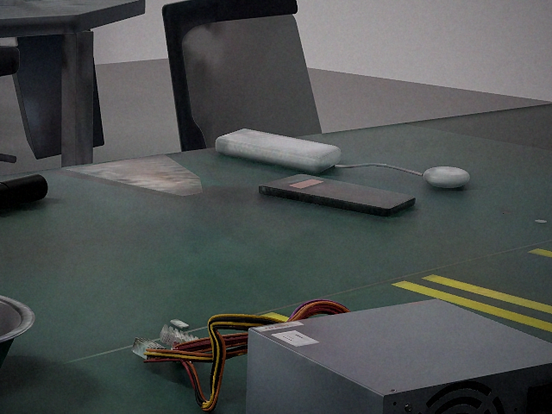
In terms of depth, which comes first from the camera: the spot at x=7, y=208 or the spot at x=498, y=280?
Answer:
spot at x=498, y=280
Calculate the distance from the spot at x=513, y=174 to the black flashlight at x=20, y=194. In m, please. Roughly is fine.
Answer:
0.7
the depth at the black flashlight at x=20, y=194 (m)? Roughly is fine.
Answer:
1.6
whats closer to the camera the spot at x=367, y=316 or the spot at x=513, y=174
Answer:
spot at x=367, y=316
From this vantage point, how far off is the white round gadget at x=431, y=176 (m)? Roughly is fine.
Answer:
1.8
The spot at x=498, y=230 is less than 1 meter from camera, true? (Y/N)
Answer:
N.
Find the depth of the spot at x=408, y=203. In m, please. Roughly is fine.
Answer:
1.7
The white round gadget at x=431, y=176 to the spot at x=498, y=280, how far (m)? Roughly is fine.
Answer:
0.4
